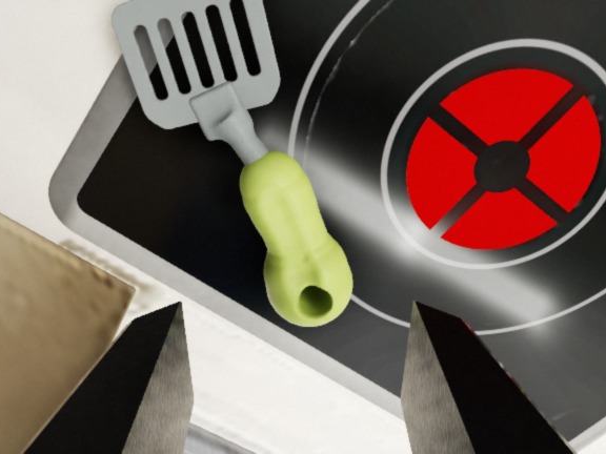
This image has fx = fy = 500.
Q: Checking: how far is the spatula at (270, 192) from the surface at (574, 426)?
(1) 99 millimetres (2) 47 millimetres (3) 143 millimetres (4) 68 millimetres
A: (3)
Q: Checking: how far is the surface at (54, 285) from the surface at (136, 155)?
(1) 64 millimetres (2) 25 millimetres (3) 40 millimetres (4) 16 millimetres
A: (3)
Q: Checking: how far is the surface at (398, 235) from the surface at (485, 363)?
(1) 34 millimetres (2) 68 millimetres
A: (2)
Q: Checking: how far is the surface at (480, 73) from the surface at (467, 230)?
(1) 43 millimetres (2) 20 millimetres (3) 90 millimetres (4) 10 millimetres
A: (1)
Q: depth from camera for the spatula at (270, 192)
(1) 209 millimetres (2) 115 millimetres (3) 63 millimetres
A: (2)
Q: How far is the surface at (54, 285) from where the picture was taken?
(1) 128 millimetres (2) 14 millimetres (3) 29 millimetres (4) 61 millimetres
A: (1)
